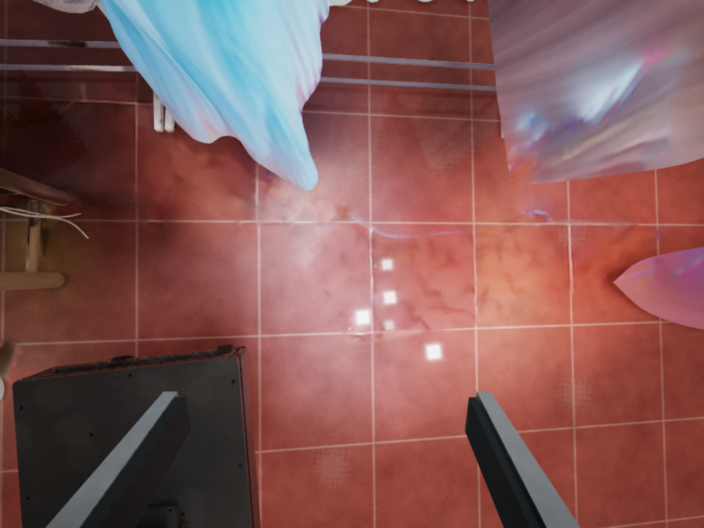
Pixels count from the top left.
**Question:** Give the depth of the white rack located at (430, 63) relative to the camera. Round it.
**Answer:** roughly 1.18 m

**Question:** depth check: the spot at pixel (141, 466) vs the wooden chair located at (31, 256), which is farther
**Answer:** the wooden chair located at (31, 256)

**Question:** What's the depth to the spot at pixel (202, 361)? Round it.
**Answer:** roughly 0.87 m

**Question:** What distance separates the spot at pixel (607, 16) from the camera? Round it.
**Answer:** roughly 0.67 m

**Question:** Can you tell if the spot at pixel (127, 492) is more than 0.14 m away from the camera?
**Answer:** no

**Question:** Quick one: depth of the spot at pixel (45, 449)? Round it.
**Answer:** roughly 0.82 m

